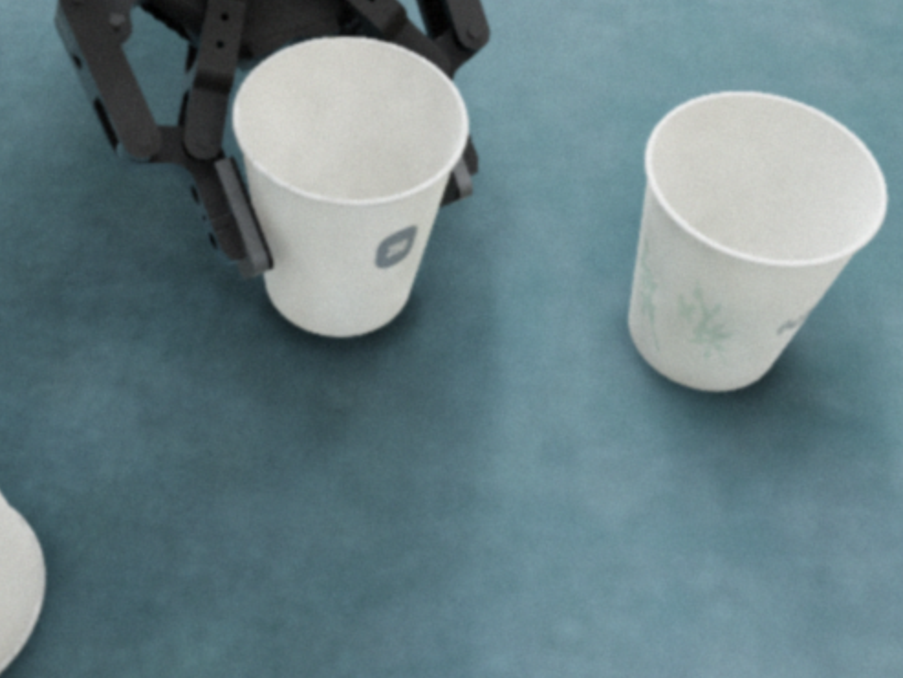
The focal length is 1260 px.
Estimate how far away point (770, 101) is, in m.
0.41
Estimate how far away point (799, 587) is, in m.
0.39
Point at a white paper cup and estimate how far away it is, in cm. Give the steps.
Pixel: (337, 178)
Edges: (332, 36), (391, 320)
Size in pixels = √((391 − 332)² + (320 − 36)²) = 290 px
Physical size ≈ 9.8 cm
Distance from the camera = focal length × physical size ÷ size in pixels = 1260 × 9.8 ÷ 290 = 42.6 cm
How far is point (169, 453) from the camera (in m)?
0.41
